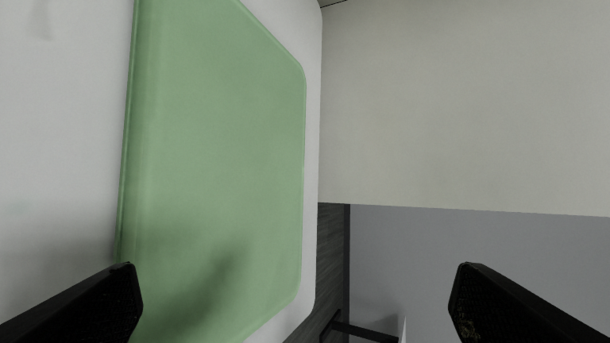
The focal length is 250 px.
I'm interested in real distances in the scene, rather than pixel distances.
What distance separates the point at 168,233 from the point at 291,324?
29.3 cm

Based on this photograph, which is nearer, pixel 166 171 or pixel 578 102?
pixel 166 171

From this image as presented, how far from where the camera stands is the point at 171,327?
18.7 centimetres

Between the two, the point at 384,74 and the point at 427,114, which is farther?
the point at 384,74

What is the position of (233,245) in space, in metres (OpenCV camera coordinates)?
(-0.070, 0.074, 0.248)

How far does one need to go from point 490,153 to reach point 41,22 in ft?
1.62

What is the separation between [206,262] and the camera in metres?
0.22

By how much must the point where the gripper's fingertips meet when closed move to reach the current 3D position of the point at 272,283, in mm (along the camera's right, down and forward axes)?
(-37, 103, 230)

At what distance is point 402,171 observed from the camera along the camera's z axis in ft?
1.42

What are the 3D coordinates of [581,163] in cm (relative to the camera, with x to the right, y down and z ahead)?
(37.5, -1.1, 33.9)

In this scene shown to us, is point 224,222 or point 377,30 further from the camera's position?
point 377,30

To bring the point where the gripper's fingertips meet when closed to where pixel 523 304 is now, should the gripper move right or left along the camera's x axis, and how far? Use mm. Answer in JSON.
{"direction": "right", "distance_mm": 52}

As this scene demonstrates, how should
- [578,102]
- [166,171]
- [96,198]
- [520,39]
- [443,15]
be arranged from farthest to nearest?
[443,15] > [520,39] > [578,102] > [166,171] > [96,198]

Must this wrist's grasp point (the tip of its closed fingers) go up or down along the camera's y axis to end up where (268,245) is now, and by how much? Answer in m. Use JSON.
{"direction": "down", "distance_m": 0.054}

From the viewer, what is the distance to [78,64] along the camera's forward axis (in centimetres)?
15.1

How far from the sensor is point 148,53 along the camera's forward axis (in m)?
0.17

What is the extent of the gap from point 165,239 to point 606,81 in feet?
1.82

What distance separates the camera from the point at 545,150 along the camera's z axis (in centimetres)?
35.6

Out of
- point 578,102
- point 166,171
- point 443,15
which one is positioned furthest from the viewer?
point 443,15

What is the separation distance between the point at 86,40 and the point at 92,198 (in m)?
0.10

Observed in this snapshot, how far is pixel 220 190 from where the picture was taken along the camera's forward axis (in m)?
0.23

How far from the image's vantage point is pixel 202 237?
0.21 meters

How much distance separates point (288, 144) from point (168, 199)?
0.627 ft

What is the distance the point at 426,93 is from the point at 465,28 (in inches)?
4.62

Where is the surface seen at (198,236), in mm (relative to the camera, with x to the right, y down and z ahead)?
(-89, 54, 209)

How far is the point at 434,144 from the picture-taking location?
0.41m

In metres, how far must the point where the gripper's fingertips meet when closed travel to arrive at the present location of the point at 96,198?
0.15
